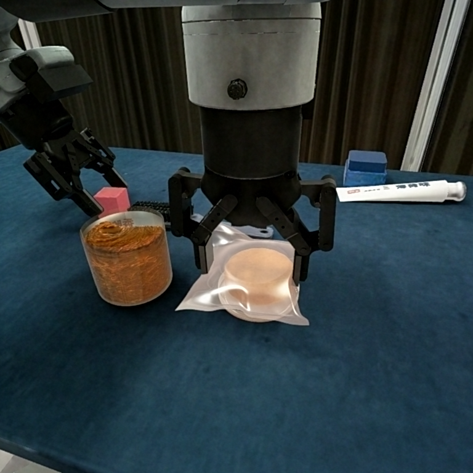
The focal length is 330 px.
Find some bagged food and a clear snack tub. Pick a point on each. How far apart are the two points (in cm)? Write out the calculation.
Bagged food: at (236, 270), depth ≈ 30.6 cm
Clear snack tub: at (128, 274), depth ≈ 30.6 cm
Difference in the image plane ≈ 10.1 cm
Depth difference = 30.6 - 30.6 = 0.0 cm
Distance = √(difference in the image plane² + depth difference²) = √(10.1² + 0.0²) = 10.1 cm
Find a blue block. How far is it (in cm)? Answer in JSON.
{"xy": [366, 169], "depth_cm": 54.3}
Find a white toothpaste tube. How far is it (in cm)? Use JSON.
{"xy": [440, 193], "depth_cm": 49.5}
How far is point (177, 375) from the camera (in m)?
0.263
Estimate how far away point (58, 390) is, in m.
0.254
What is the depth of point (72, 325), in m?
0.311
